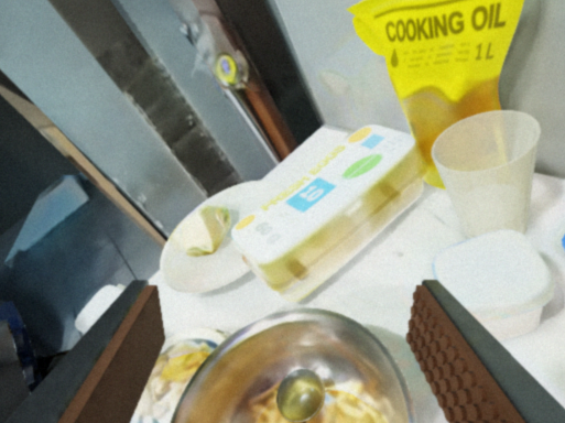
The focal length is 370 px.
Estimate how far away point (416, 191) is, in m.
0.479
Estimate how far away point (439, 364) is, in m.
0.089
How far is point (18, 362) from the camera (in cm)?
18.2
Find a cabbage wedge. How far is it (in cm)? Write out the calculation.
Location: (202, 223)
Edge pixels: (205, 205), (208, 254)
Apparent span = sqrt((208 - 205)^2 + (254 - 205)^2) = 49 px
Actual span: about 8.4 cm
Distance from the camera = focal length * actual span / apparent span = 370 * 8.4 / 49 = 63.4 cm
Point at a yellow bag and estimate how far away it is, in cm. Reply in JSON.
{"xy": [430, 54], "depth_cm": 35.2}
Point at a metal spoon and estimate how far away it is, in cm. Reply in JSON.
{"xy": [304, 386], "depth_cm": 37.6}
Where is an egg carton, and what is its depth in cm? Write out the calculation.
Location: (285, 228)
Edge pixels: (254, 273), (418, 146)
Apparent span = sqrt((418 - 254)^2 + (273 - 146)^2) = 207 px
Actual span: about 24.8 cm
Distance from the camera = focal length * actual span / apparent span = 370 * 24.8 / 207 = 44.3 cm
